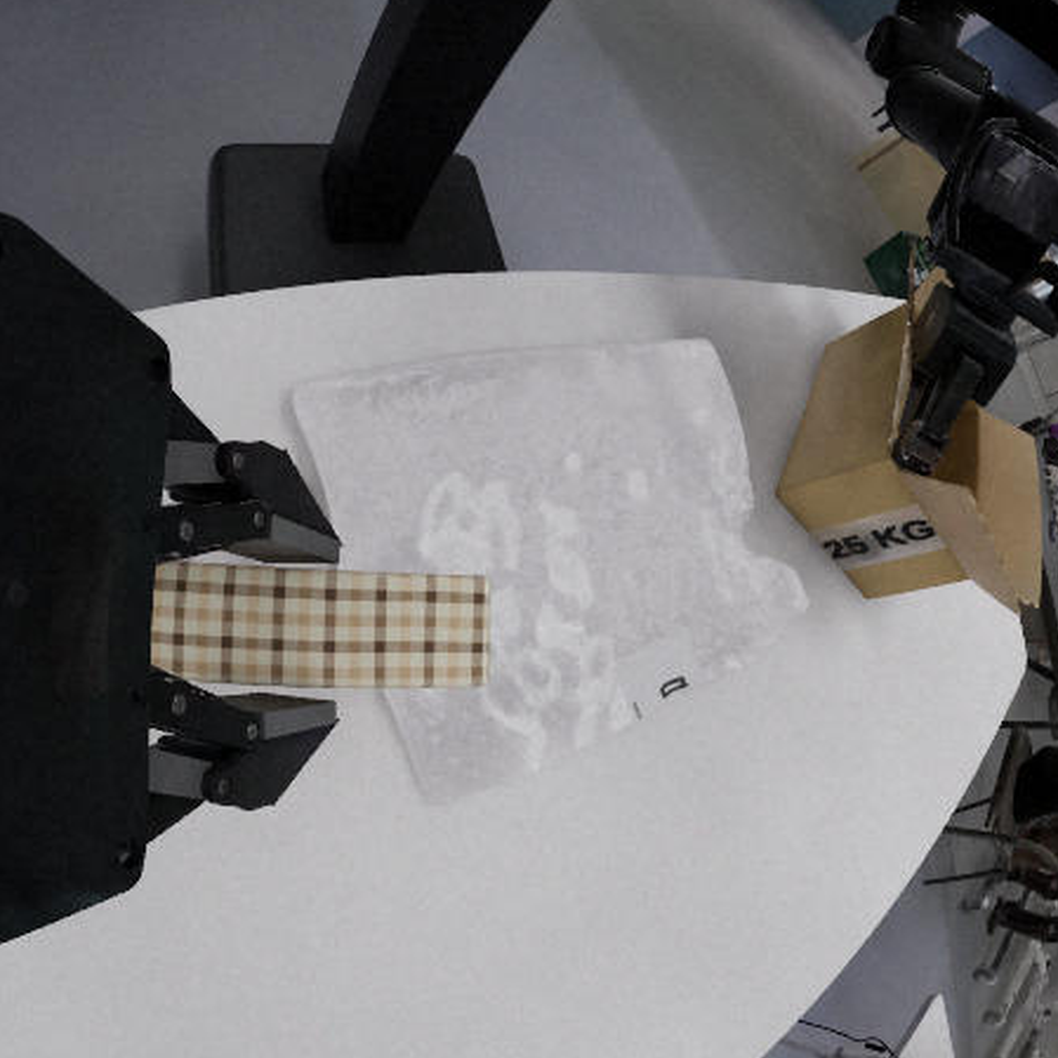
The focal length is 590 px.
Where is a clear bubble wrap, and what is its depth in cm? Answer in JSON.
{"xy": [590, 583], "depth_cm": 30.3}
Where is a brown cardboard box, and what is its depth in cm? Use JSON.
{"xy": [964, 517], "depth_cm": 30.1}
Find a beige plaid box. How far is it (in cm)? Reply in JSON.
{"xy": [272, 604], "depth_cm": 13.7}
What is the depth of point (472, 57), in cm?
59.5
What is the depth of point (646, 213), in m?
1.78
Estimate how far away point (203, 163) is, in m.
1.01
